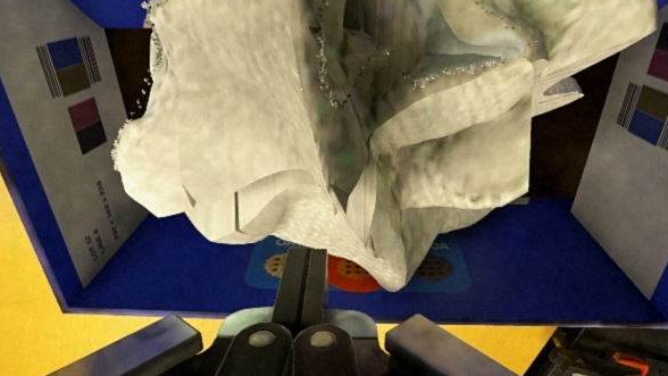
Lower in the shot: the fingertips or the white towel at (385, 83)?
The fingertips
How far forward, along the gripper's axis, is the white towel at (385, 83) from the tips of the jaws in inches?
0.8
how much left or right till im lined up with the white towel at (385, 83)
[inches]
0.9 to the right
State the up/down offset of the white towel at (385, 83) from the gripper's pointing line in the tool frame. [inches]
2.1 up
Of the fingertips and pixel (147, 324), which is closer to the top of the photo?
The fingertips
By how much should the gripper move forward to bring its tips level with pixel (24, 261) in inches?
10.6
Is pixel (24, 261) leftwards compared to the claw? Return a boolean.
True
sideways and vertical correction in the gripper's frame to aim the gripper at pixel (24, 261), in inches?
11.8 to the left, 5.8 down
